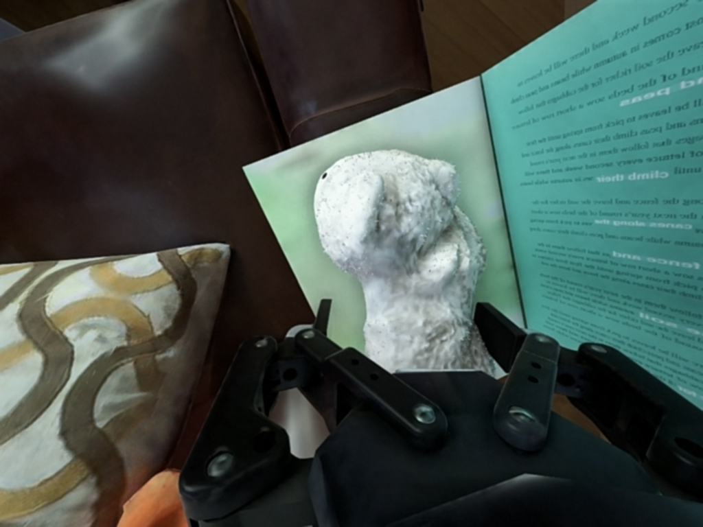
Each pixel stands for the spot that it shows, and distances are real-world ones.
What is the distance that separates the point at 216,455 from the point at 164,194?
377 mm

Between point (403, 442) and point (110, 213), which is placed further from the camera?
point (110, 213)

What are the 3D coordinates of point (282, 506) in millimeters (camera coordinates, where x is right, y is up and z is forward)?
(-16, -56, 59)

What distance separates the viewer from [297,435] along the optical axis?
32.8 cm

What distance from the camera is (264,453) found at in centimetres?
6.1

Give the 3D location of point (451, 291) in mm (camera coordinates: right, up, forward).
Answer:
(49, -14, 125)

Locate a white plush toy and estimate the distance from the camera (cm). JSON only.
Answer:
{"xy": [415, 243], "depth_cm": 11.5}

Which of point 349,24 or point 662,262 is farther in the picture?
point 349,24

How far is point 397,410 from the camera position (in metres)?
0.069

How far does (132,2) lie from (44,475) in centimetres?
49.0

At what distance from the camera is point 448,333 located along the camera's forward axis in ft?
0.397

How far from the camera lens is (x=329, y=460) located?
62mm

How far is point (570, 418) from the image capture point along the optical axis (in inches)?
45.63

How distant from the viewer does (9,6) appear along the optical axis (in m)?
0.674

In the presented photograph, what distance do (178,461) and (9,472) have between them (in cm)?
21.4

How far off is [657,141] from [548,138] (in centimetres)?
4.4

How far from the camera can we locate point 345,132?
155mm

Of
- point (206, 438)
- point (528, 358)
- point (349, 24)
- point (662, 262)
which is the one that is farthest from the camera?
point (349, 24)
